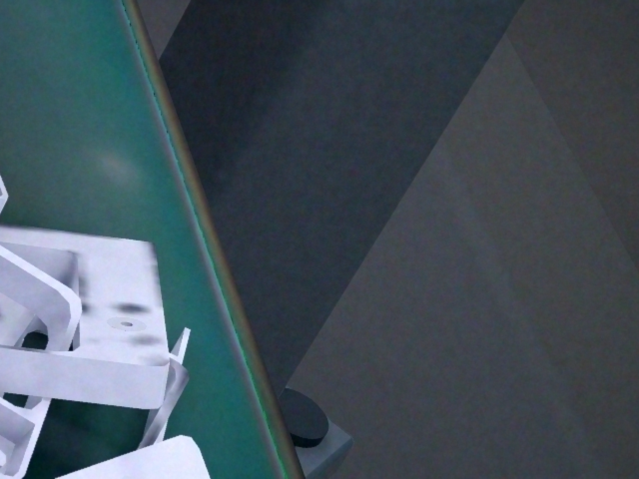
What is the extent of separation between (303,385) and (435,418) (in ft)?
0.461

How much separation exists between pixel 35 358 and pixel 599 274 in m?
2.013

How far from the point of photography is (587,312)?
2436 millimetres

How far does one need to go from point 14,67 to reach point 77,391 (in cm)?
21.7

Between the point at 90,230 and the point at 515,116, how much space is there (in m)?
2.079

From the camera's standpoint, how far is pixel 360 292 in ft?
7.374

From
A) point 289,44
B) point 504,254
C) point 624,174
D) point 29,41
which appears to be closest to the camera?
point 29,41

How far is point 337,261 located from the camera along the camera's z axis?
1.128 meters

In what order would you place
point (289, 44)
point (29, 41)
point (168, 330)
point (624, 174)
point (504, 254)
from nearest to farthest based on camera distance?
1. point (168, 330)
2. point (29, 41)
3. point (289, 44)
4. point (504, 254)
5. point (624, 174)

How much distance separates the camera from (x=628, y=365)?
2.388m

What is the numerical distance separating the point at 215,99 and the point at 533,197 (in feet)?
4.996

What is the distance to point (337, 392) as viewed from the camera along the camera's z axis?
2.091 meters

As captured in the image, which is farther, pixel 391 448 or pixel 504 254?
pixel 504 254

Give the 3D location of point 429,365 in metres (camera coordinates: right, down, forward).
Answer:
(0.105, 0.120, 2.202)

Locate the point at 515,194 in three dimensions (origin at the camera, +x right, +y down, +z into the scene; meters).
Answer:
(0.218, -0.050, 2.574)

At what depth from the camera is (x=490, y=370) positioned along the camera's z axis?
224.9cm

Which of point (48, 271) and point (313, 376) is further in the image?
point (313, 376)

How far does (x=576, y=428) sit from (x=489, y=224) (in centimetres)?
32.5

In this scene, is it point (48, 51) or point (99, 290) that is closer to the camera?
point (99, 290)

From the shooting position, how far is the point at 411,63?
1062 millimetres

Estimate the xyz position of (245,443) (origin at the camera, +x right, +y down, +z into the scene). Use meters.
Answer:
(-0.020, 0.056, 0.636)

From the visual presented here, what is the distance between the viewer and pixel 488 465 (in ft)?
6.938

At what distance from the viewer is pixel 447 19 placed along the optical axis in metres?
1.051
